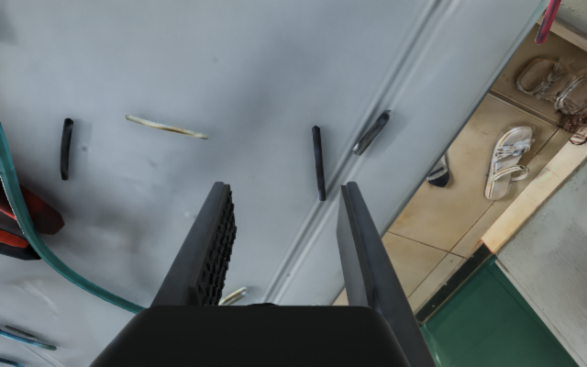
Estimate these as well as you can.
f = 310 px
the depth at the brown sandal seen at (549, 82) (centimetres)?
Approximately 79.0 cm.
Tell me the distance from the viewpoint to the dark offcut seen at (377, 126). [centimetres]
Approximately 16.1 cm.
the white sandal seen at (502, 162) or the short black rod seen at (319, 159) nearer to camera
The short black rod.
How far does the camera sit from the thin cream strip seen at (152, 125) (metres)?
Approximately 0.158 m.
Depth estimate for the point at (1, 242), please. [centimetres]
Approximately 18.2 cm.
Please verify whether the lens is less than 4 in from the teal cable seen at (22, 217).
No.
